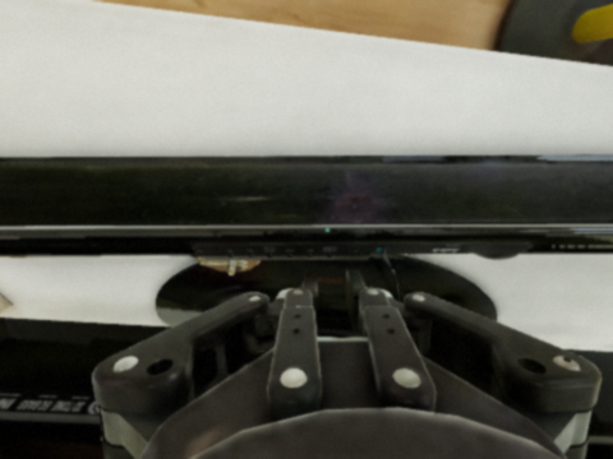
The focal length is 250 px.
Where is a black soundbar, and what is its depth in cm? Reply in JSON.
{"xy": [358, 190], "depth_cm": 16.5}
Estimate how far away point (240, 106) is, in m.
0.19
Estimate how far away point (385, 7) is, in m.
0.64
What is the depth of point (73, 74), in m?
0.18
